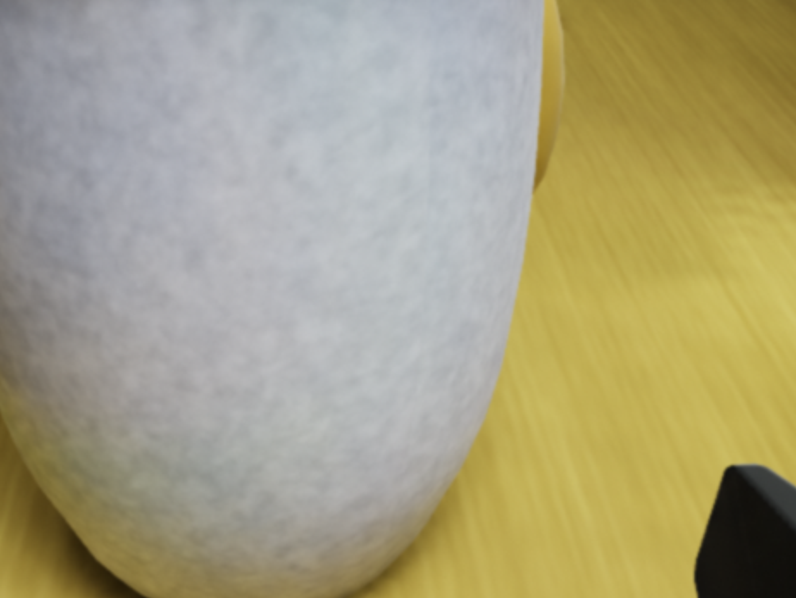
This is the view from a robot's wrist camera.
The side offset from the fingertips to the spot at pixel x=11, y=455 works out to 2.1 inches to the left.
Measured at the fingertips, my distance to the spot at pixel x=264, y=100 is 2.1 inches.
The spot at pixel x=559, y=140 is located 9.9 inches from the end effector's fingertips.
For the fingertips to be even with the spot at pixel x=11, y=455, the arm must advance 3.5 inches.
